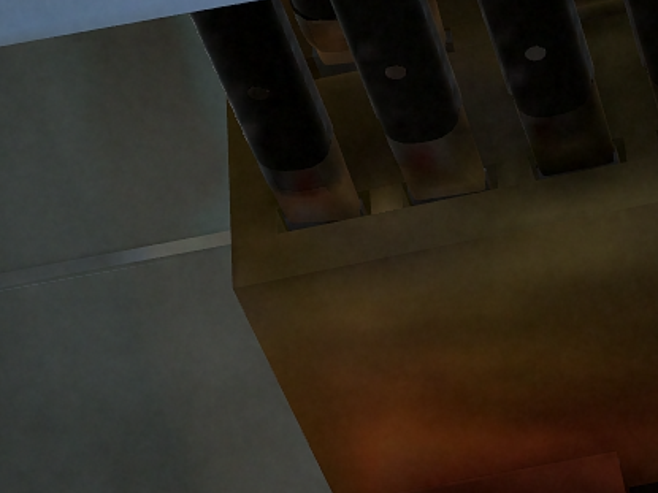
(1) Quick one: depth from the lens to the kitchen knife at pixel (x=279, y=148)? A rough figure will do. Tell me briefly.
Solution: Somewhere near 35cm.
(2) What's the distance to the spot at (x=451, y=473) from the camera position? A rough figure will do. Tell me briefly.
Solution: The depth is 40cm.
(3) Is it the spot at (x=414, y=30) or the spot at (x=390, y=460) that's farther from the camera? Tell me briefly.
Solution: The spot at (x=390, y=460) lies farther out.
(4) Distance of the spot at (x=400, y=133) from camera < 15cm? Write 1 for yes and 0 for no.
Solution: 0
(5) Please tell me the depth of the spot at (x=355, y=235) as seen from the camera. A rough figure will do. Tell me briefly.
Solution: It's roughly 36cm from the lens.
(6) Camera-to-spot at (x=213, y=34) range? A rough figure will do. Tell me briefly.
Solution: Estimated at 33cm.
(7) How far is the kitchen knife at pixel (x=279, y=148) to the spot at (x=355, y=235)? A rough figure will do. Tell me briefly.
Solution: 2cm or so.
